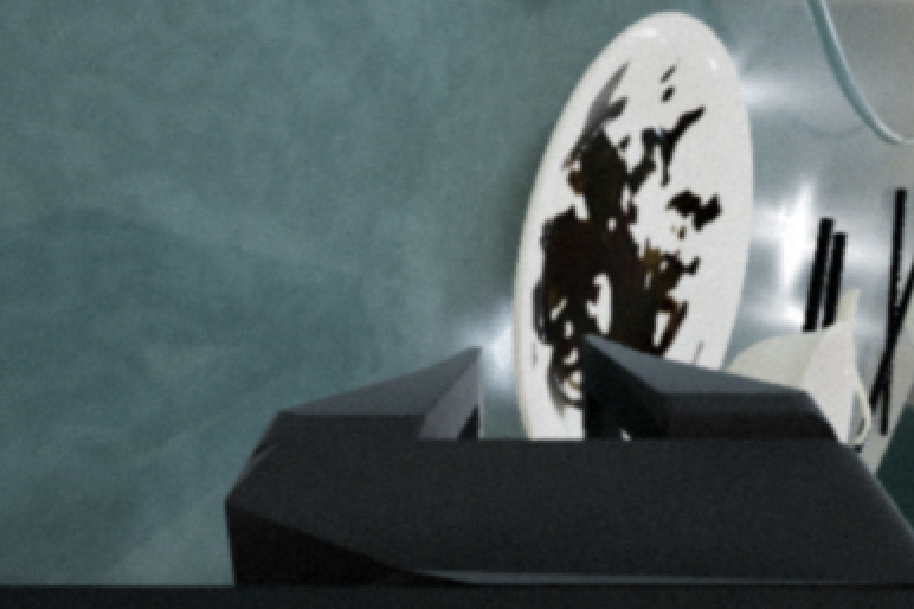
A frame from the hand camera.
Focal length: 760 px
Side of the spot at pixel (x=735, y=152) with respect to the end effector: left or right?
From what I can see, right.

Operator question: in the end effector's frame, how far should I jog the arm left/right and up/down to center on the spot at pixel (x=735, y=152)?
Go 7.1 centimeters right and 2.3 centimeters up.

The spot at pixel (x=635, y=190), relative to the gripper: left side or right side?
Right, judging by the image.

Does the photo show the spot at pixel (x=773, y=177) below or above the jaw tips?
The spot at pixel (x=773, y=177) appears above the jaw tips in the photo.

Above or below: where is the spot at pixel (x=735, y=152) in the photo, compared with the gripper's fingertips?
The spot at pixel (x=735, y=152) appears above the gripper's fingertips in the photo.

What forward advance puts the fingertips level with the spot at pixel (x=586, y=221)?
Around 5.9 centimeters forward.

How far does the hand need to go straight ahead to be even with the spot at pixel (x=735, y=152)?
Approx. 11.1 centimeters.

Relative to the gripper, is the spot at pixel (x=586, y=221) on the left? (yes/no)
no

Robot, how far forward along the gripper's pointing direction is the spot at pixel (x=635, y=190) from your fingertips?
Approx. 8.3 centimeters.

